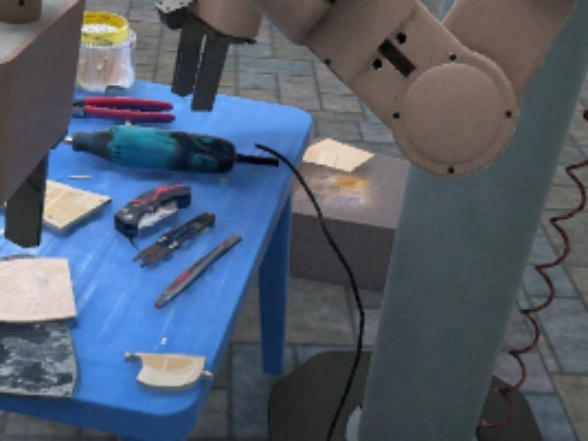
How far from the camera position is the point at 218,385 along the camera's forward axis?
146.2cm

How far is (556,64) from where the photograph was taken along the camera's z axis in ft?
2.95

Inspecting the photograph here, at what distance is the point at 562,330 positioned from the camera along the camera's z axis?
1.68 meters

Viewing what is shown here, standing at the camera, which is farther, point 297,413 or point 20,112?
point 297,413

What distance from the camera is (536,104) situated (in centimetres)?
92.2

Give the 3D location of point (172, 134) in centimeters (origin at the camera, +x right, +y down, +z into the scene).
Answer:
(-14.7, -10.2, 104.7)

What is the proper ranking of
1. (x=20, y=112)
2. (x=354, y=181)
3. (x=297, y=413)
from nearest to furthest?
(x=20, y=112), (x=297, y=413), (x=354, y=181)

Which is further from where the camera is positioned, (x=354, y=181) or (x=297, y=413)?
(x=354, y=181)

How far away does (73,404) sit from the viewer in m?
0.74

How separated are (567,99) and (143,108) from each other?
57.2 cm

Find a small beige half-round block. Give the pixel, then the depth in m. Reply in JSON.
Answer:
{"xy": [174, 369], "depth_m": 0.759}

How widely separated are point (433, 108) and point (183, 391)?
1.338ft

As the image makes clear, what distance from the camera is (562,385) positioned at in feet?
5.06

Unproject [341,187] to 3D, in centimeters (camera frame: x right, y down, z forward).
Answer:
(9.8, -6.6, 176.4)

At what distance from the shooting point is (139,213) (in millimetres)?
944

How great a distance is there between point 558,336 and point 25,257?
44.58 inches

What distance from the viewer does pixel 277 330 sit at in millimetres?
1431

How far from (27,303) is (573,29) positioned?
0.61 metres
